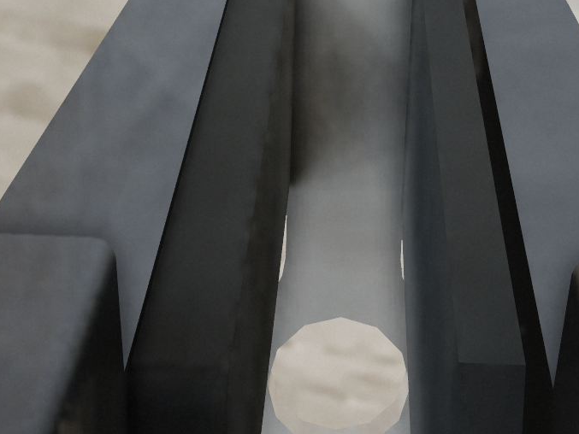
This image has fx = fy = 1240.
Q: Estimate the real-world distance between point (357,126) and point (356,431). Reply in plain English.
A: They're about 21 millimeters apart.
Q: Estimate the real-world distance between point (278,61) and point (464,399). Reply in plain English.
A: They're about 26 millimeters apart.
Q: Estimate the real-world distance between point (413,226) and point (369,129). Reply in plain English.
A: They're about 14 millimeters apart.
